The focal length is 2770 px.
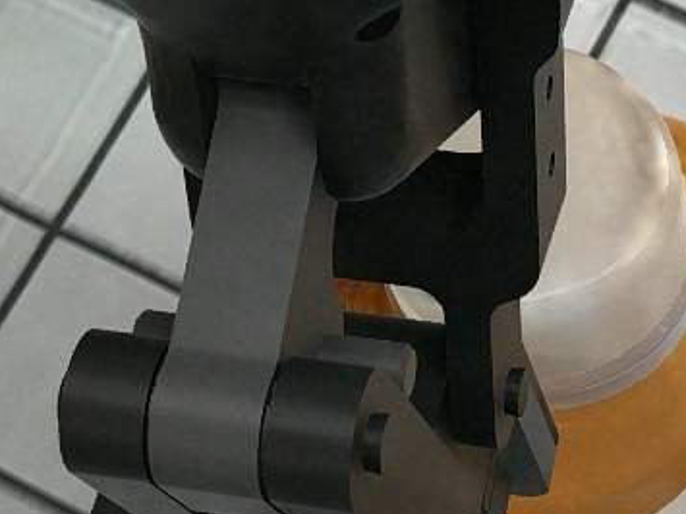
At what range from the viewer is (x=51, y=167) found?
21.24 inches

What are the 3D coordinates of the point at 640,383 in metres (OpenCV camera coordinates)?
(0.038, 0.016, 0.350)

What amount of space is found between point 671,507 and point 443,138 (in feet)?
0.470

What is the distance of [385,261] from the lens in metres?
0.261

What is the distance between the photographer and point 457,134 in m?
0.333

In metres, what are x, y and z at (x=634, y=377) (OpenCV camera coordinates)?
(0.037, 0.015, 0.350)

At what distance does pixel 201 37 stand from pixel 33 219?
325 mm

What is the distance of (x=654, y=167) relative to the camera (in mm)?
326

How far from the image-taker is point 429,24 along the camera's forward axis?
22.7cm

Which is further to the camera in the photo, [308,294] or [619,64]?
[619,64]

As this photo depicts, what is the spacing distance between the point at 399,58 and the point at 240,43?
0.044 ft

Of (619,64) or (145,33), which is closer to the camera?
(145,33)

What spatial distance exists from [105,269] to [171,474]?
0.312 m

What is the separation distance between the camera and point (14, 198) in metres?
0.538

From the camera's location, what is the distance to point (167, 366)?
22.0 centimetres

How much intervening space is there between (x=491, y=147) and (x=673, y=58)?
0.294m

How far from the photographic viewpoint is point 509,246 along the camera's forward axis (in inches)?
10.06

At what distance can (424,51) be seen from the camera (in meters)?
0.226

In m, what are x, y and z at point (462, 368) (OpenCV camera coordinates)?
(0.012, 0.011, 0.267)

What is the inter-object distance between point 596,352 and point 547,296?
16mm
